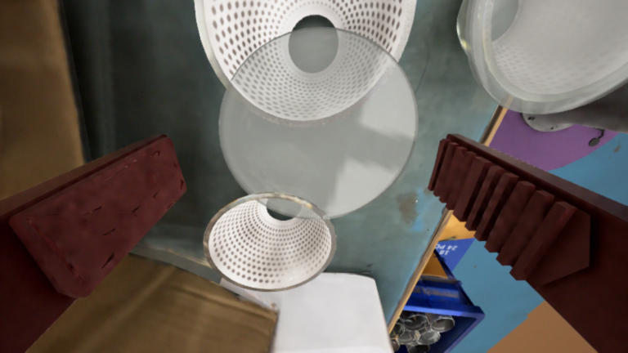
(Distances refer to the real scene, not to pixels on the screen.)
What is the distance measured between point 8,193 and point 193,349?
171 millimetres

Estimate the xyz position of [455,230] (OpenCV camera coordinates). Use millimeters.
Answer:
(515, 199, 780)

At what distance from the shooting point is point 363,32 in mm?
102

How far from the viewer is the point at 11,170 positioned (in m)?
0.141

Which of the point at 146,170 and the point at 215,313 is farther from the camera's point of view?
the point at 215,313

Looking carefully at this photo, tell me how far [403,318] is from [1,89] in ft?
2.574

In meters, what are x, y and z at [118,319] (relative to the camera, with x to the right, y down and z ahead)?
(-0.120, 0.088, 0.131)

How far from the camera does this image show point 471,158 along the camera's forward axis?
62mm

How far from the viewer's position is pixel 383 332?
16.7cm

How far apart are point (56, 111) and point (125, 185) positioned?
0.124m

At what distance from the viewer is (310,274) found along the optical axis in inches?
5.37

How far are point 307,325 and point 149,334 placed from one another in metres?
0.104

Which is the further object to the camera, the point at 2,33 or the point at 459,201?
the point at 2,33

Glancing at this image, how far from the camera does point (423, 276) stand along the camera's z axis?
2.176ft

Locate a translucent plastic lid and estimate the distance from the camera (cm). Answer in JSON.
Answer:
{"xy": [278, 136], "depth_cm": 9.2}

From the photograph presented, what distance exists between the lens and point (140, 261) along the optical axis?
0.535 feet

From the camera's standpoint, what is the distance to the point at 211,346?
13.6 cm

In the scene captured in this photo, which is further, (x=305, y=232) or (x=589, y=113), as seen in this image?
(x=589, y=113)
